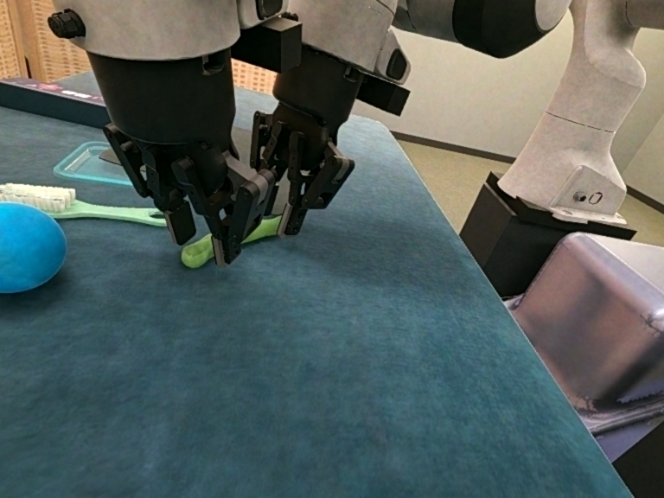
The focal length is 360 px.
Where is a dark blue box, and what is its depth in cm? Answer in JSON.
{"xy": [78, 105], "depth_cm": 51.9}
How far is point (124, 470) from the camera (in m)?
0.181
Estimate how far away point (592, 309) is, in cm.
46.9
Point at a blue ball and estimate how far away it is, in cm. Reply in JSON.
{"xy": [35, 248], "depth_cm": 23.5}
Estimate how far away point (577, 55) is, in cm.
55.1
